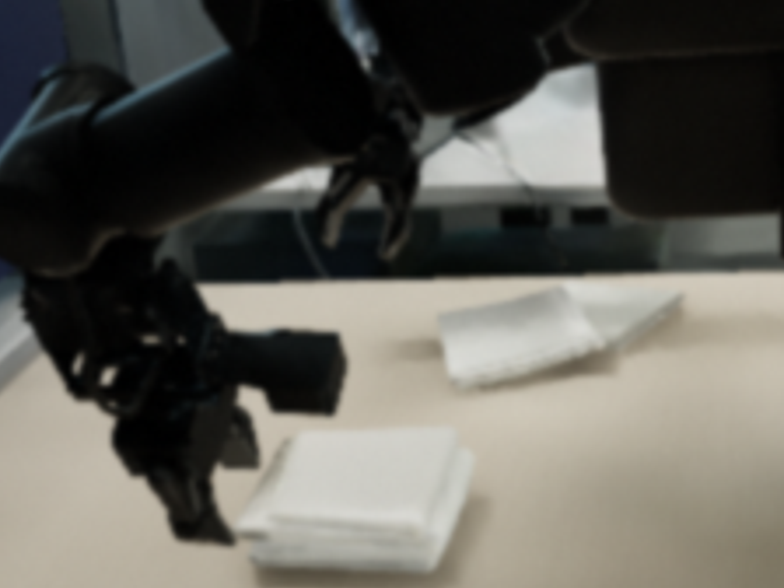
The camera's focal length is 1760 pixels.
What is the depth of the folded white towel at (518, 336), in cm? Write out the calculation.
True size ~ 15.8 cm
Edges: (444, 353), (587, 321)
Size in the image = sqrt((587 - 444)**2 + (353 - 321)**2) = 147 px
Distance = focal length * true size / size in the image = 1760 * 15.8 / 147 = 189.2 cm
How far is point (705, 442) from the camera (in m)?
1.697
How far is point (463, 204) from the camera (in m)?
2.377
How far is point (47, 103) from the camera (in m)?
1.006
